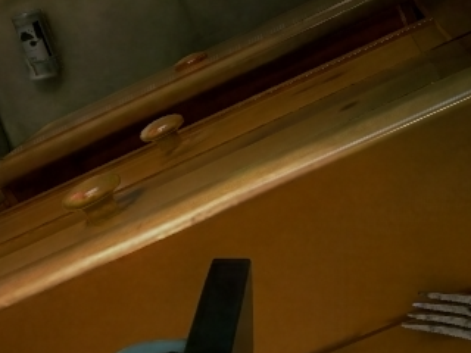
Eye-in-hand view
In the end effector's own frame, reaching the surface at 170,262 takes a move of 100 millimeters left, 79 millimeters down and 182 millimeters forward.
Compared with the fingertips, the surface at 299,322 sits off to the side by 43 millimeters left.
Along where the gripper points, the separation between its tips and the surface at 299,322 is 181 millimeters.
